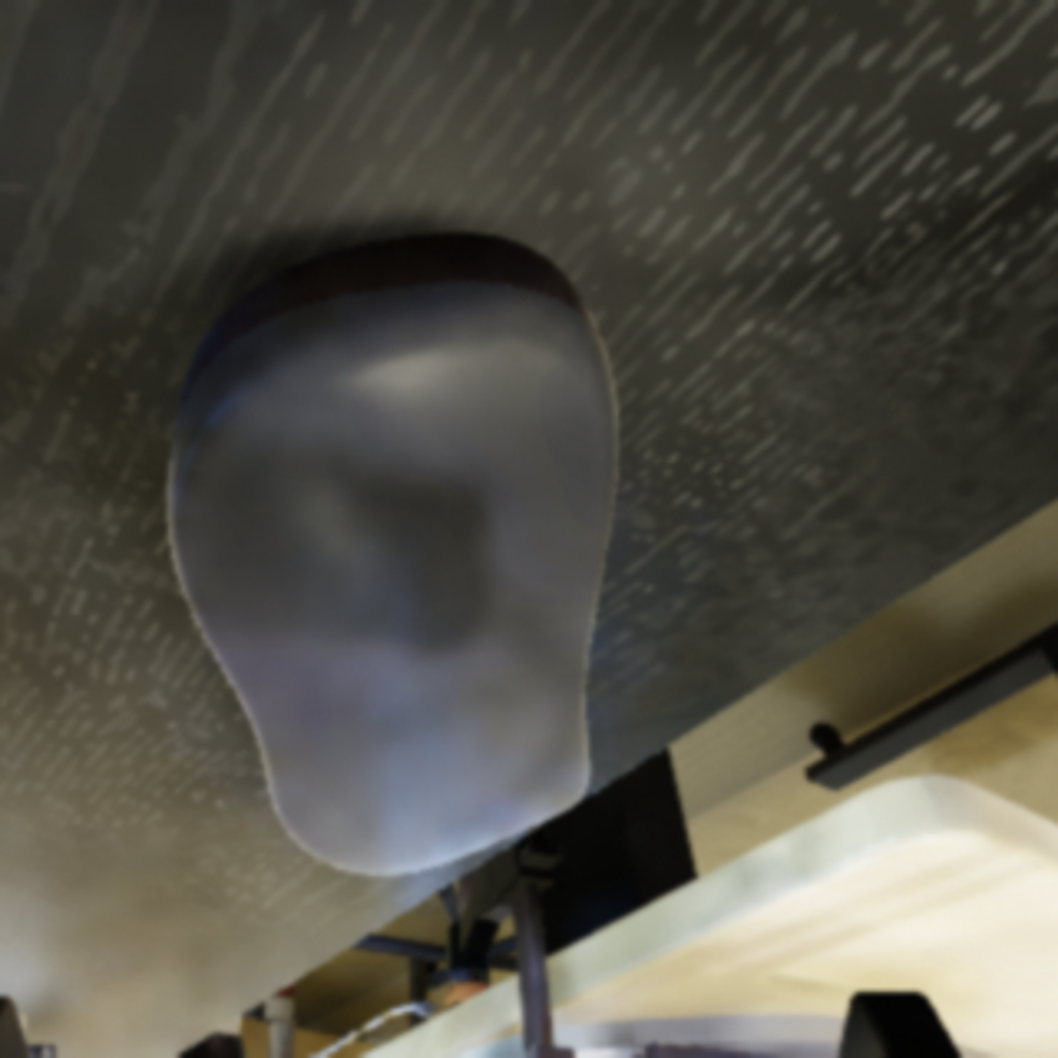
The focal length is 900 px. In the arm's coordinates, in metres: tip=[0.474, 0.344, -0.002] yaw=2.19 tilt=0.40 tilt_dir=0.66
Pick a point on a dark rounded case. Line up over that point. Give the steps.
Dark rounded case: at (428, 623)
Where the gripper would land: (432, 589)
Offset right in the picture ~ -0.002 m
Offset up in the picture ~ -0.007 m
Picture right, in the arm's axes = (cos(yaw), sin(yaw)) = (cos(2.19), sin(2.19)) = (-0.580, 0.814)
Picture up, in the arm's axes = (-sin(yaw), cos(yaw)) = (-0.814, -0.580)
Move = offset right * picture right + offset up * picture up = -0.002 * (-0.580, 0.814) + (-0.007) * (-0.814, -0.580) = (0.007, 0.002) m
New position = tip + move = (0.474, 0.344) + (0.007, 0.002) = (0.481, 0.346) m
Length of the move = sqrt(0.007**2 + 0.002**2) = 0.007 m
Lined up to begin with (within 0.02 m)? 0.007 < 0.02, so yes
